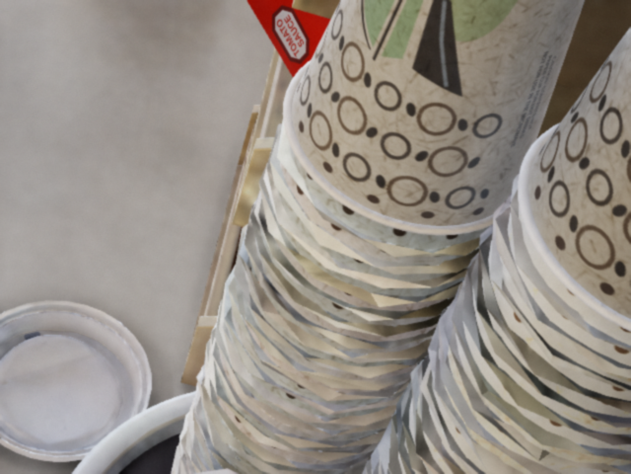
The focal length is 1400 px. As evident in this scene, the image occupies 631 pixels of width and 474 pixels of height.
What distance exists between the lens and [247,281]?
525mm

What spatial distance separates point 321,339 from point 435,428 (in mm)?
59

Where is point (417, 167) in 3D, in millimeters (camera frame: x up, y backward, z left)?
(22, -438, -32)

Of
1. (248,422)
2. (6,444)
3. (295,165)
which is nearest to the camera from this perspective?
(295,165)

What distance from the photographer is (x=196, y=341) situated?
0.704 m

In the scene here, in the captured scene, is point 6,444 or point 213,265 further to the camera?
point 213,265

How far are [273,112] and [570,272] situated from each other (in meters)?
0.259

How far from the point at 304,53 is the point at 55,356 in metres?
0.218

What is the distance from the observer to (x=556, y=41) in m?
0.416

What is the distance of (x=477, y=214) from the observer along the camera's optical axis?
1.503 ft

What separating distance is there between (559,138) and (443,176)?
55 millimetres

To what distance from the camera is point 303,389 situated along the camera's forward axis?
53.0cm

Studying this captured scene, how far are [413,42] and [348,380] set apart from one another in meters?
0.155

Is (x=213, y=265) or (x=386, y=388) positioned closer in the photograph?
(x=386, y=388)

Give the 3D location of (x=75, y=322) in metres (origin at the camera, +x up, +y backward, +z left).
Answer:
(-0.045, -0.731, 0.125)

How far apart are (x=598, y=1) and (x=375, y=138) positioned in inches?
5.22

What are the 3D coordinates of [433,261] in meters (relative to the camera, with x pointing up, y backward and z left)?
(-0.008, -0.470, -0.040)

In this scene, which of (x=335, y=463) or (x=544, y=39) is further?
(x=335, y=463)

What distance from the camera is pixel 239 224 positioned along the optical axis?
0.636 m

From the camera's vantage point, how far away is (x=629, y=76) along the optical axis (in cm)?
36.0

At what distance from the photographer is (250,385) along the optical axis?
1.771ft

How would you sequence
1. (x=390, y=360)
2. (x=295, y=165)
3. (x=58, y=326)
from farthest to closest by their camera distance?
1. (x=58, y=326)
2. (x=390, y=360)
3. (x=295, y=165)

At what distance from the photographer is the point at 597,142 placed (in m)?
0.371
